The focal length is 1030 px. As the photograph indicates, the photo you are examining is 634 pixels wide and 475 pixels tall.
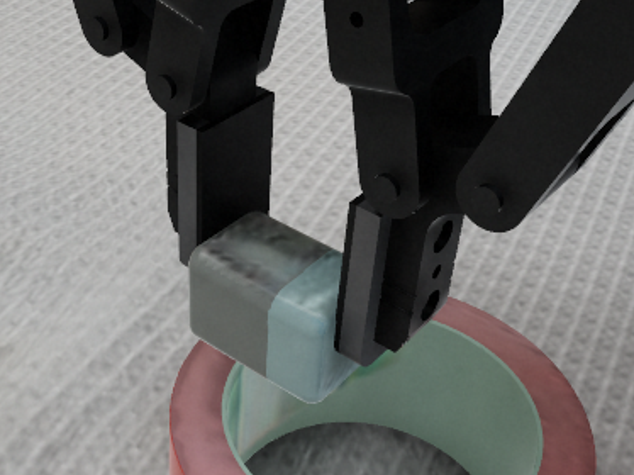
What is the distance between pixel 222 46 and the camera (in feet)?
0.651

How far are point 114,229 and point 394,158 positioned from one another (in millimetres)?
238

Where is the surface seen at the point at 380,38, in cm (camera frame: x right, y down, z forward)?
(0.9, -2.9, 15.3)

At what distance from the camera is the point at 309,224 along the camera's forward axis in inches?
15.81

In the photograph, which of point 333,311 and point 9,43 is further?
point 9,43

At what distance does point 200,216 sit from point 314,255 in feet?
0.079

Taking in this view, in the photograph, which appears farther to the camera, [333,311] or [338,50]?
[333,311]

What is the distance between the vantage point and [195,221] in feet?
0.686

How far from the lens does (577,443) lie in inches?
10.19

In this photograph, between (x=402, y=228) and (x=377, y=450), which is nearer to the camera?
(x=402, y=228)

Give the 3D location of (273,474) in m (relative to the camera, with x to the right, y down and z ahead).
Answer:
(-0.013, 0.068, 0.300)

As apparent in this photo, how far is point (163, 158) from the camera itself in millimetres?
431

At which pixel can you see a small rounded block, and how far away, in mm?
[294, 370], 202 mm

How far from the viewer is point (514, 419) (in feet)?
0.914

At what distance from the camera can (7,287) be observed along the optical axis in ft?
1.168

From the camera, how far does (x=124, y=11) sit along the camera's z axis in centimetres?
19.5

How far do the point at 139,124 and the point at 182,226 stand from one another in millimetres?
249

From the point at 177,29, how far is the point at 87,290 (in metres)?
0.189
